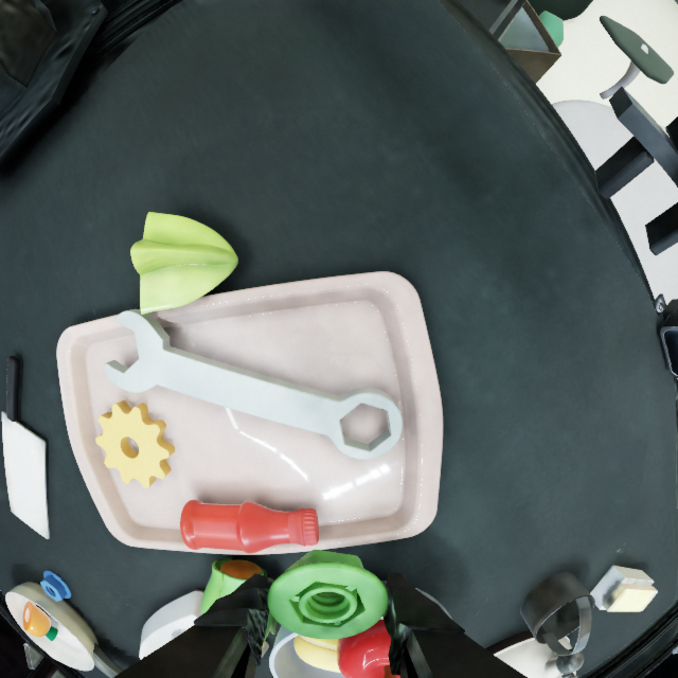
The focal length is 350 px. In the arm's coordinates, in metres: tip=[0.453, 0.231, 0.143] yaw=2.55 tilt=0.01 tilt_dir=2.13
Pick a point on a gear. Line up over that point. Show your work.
Gear: pixel (141, 469)
Going straight down, the gripper lands at: (331, 467)
Error right in the image ≈ -0.112 m
Error up in the image ≈ -0.005 m
Image right, in the arm's axes = (cos(yaw), sin(yaw)) = (cos(2.55), sin(2.55)) = (-0.830, 0.558)
Image up, in the arm's axes = (-sin(yaw), cos(yaw)) = (-0.558, -0.830)
Move = error right × image right + error up × image up = -0.112 × (-0.830, 0.558) + (-0.005) × (-0.558, -0.830) = (0.096, -0.058) m
Target = tip + move = (0.453, 0.231) + (0.096, -0.058) = (0.549, 0.173) m
Length of the move = √(0.096² + (-0.058)²) = 0.112 m
Lined up before the move (within 0.02 m)? 0.112 ≥ 0.02, so no
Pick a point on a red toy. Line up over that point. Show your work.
Red toy: pixel (252, 524)
Going straight down, the gripper lands at: (331, 467)
Error right in the image ≈ -0.041 m
Error up in the image ≈ -0.024 m
Image right, in the arm's axes = (cos(yaw), sin(yaw)) = (cos(2.55), sin(2.55)) = (-0.830, 0.558)
Image up, in the arm's axes = (-sin(yaw), cos(yaw)) = (-0.558, -0.830)
Move = error right × image right + error up × image up = -0.041 × (-0.830, 0.558) + (-0.024) × (-0.558, -0.830) = (0.047, -0.003) m
Target = tip + move = (0.453, 0.231) + (0.047, -0.003) = (0.500, 0.228) m
Length of the move = √(0.047² + (-0.003)²) = 0.047 m
Lined up before the move (within 0.02 m)? 0.047 ≥ 0.02, so no
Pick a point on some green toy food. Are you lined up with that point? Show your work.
Green toy food: pixel (179, 244)
Going straight down, the gripper lands at: (331, 467)
Error right in the image ≈ -0.072 m
Error up in the image ≈ 0.118 m
Image right, in the arm's axes = (cos(yaw), sin(yaw)) = (cos(2.55), sin(2.55)) = (-0.830, 0.558)
Image up, in the arm's axes = (-sin(yaw), cos(yaw)) = (-0.558, -0.830)
Move = error right × image right + error up × image up = -0.072 × (-0.830, 0.558) + 0.118 × (-0.558, -0.830) = (-0.006, -0.138) m
Target = tip + move = (0.453, 0.231) + (-0.006, -0.138) = (0.447, 0.093) m
Length of the move = √((-0.006)² + (-0.138)²) = 0.138 m
Lined up (within 0.02 m)? 0.138 ≥ 0.02, so no
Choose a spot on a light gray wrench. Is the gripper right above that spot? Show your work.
Light gray wrench: pixel (199, 381)
Going straight down, the gripper lands at: (331, 467)
Error right in the image ≈ -0.066 m
Error up in the image ≈ 0.051 m
Image right, in the arm's axes = (cos(yaw), sin(yaw)) = (cos(2.55), sin(2.55)) = (-0.830, 0.558)
Image up, in the arm's axes = (-sin(yaw), cos(yaw)) = (-0.558, -0.830)
Move = error right × image right + error up × image up = -0.066 × (-0.830, 0.558) + 0.051 × (-0.558, -0.830) = (0.026, -0.079) m
Target = tip + move = (0.453, 0.231) + (0.026, -0.079) = (0.479, 0.152) m
Length of the move = √(0.026² + (-0.079)²) = 0.083 m
Lined up (within 0.02 m)? 0.083 ≥ 0.02, so no
